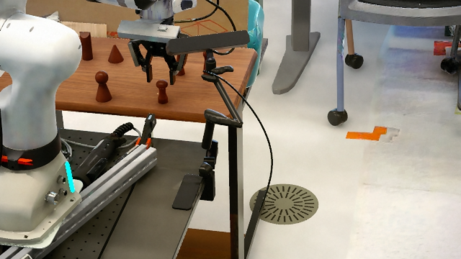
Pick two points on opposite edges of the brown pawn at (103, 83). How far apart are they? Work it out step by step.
True size ~ 7.7 cm
Endpoints: (103, 70), (104, 102)
Size in the image = sqrt((104 - 103)**2 + (102 - 70)**2) = 32 px
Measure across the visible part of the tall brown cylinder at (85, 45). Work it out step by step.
True size ~ 7.5 cm
Endpoints: (84, 31), (88, 60)
Size in the image = sqrt((88 - 84)**2 + (60 - 31)**2) = 29 px
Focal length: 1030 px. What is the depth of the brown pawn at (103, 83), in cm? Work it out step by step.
Depth = focal length * true size / size in the image = 1030 * 7.7 / 32 = 247.8 cm
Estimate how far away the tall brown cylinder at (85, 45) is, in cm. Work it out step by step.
Depth = focal length * true size / size in the image = 1030 * 7.5 / 29 = 266.4 cm
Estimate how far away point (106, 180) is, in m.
2.083
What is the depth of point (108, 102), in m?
2.408
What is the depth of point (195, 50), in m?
2.079
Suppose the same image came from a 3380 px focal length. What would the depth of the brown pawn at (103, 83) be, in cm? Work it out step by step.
Depth = focal length * true size / size in the image = 3380 * 7.7 / 32 = 813.3 cm
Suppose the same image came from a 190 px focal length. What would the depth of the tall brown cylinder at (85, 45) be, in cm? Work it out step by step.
Depth = focal length * true size / size in the image = 190 * 7.5 / 29 = 49.1 cm
